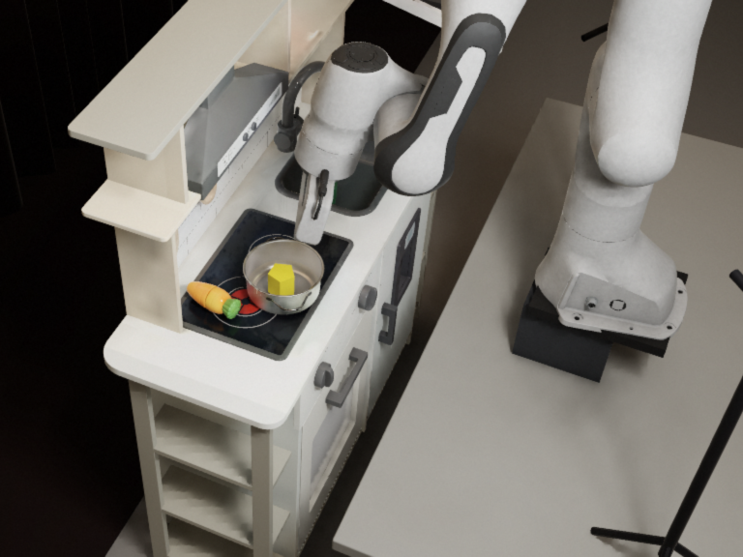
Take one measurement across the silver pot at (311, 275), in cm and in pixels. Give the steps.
Real span ≈ 11.7 cm
Opposite edges: (243, 275), (322, 275)
Apparent span = 322 − 243 = 79 px
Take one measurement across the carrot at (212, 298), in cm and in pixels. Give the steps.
Real span ≈ 8.8 cm
Opposite edges: (187, 285), (238, 311)
Apparent span = √((238 − 187)² + (311 − 285)²) = 57 px
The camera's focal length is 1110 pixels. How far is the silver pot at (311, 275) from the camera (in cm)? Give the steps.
Depth = focal length × real span / apparent span = 1110 × 11.7 / 79 = 164.4 cm
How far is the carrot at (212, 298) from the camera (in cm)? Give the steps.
Depth = focal length × real span / apparent span = 1110 × 8.8 / 57 = 171.4 cm
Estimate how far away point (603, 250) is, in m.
1.56
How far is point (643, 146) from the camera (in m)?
1.35
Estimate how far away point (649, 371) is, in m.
1.73
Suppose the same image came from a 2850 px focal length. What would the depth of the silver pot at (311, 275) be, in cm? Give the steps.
Depth = focal length × real span / apparent span = 2850 × 11.7 / 79 = 422.1 cm
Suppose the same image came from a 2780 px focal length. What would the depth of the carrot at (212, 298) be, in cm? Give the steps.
Depth = focal length × real span / apparent span = 2780 × 8.8 / 57 = 429.2 cm
